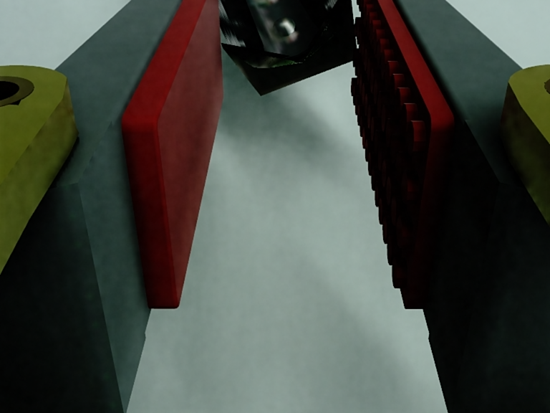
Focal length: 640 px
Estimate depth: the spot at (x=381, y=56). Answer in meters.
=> Maybe 0.075m.
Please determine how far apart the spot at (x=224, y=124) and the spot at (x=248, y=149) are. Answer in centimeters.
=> About 0.8cm.
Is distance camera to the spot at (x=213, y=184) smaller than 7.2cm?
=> No
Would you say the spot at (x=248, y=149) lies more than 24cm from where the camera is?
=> No
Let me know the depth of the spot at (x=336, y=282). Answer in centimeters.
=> Roughly 11.5cm.
